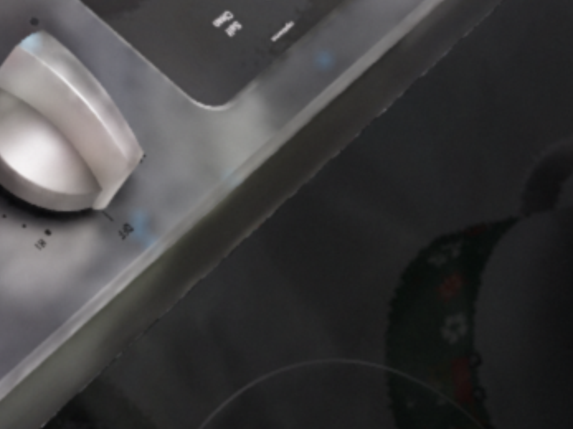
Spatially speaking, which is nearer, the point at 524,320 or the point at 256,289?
the point at 256,289

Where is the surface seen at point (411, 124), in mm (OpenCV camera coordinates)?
(43, -31, 1307)

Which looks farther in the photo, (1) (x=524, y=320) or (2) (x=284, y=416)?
(1) (x=524, y=320)

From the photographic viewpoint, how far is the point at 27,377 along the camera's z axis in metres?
1.151

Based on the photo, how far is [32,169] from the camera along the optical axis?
1173mm

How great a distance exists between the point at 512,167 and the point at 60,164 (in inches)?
8.78

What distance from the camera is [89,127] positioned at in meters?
1.174

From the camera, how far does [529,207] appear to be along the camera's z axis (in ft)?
4.409

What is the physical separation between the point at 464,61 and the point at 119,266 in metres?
0.200

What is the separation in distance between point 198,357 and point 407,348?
10.1cm

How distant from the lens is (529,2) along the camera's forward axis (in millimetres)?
1369

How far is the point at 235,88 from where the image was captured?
49.89 inches

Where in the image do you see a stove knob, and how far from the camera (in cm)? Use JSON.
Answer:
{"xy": [55, 139], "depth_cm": 117.9}

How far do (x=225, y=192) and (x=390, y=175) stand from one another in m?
0.086

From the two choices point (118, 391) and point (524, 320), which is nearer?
point (118, 391)

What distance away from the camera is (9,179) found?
1.175 meters

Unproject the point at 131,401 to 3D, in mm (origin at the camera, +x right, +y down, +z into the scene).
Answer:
(-48, 58, 1181)

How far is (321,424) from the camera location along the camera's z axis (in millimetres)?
1242
